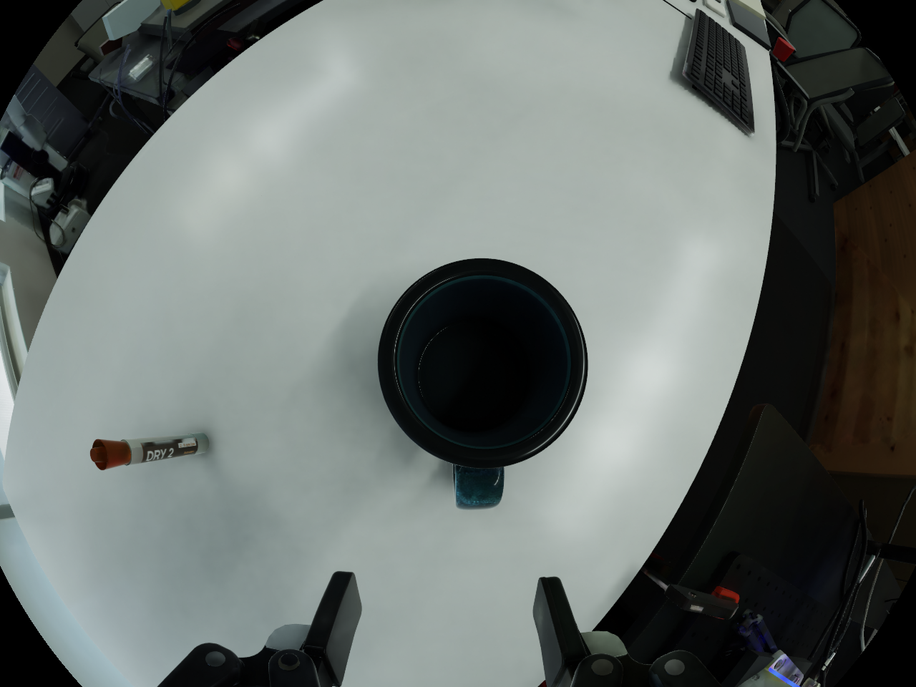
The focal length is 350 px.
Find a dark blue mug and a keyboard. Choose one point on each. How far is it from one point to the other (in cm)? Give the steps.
Dark blue mug: pixel (512, 387), depth ≈ 24.1 cm
Keyboard: pixel (729, 69), depth ≈ 34.4 cm
Gap across the image ≈ 67.2 cm
Depth gap = 34.4 − 24.1 = 10.3 cm
Total distance = √(gap across the image² + depth gap²) = √(67.2² + 10.3²) = 68.0 cm
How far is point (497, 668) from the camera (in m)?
0.21
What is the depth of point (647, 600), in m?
0.96
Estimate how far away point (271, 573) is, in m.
0.22
